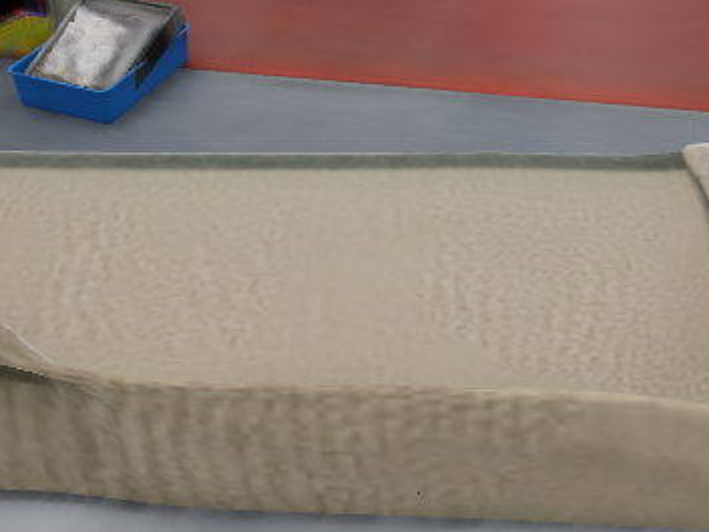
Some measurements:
- Less than 10 feet between the lens and the crumpled white sheet at column 91, row 33?
- Yes.
- Less than 5 feet between the lens and the surface at column 665, row 135?
- No.
- Less than 1.6 feet between the lens and the surface at column 553, row 203?
- Yes.
- Less than 15 feet between the lens and the surface at column 145, row 87?
- Yes.
- Less than 0.55 feet between the lens and the surface at column 368, row 302?
- No.
